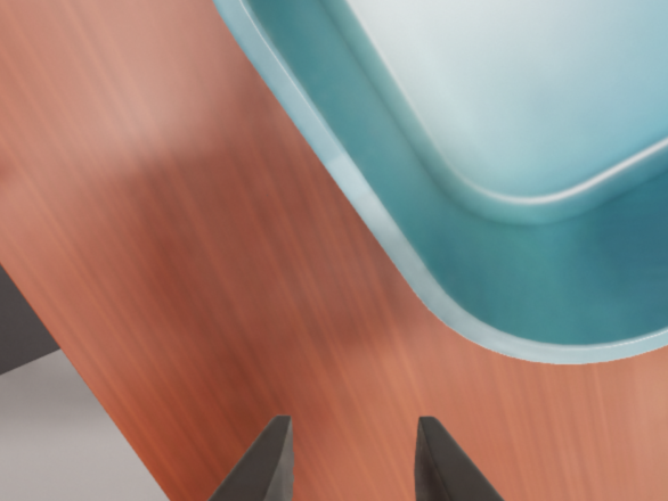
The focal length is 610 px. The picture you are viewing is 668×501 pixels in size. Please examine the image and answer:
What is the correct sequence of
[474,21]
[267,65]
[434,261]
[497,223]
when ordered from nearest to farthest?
1. [267,65]
2. [434,261]
3. [474,21]
4. [497,223]

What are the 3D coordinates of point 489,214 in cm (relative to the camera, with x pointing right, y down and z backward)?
(5.1, -1.2, -19.8)

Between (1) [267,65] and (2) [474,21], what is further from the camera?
(2) [474,21]

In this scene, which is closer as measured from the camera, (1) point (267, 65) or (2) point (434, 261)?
(1) point (267, 65)

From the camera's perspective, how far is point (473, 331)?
14.7 cm

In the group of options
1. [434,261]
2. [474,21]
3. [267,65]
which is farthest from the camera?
[474,21]

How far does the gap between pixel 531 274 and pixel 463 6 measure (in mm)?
79

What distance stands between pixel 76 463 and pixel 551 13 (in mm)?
1363

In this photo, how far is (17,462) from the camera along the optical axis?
1285mm

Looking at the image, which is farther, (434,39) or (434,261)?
(434,39)

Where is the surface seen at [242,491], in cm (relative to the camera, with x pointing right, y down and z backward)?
(-1.2, 3.1, -7.8)

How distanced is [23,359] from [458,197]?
2.690 ft

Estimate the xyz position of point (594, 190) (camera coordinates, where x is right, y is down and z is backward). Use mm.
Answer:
(86, -20, -196)

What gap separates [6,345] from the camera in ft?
2.758

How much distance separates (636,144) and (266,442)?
158 mm

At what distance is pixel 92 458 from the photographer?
1276 millimetres

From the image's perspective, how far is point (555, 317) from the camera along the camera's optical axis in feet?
0.519

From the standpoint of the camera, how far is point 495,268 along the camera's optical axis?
0.566ft

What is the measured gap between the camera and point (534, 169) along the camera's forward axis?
7.68 inches

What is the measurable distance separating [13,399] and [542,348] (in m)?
1.282

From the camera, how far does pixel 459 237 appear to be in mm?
176

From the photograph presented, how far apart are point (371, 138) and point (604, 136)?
0.086 metres

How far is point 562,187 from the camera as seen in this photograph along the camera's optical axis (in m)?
0.198
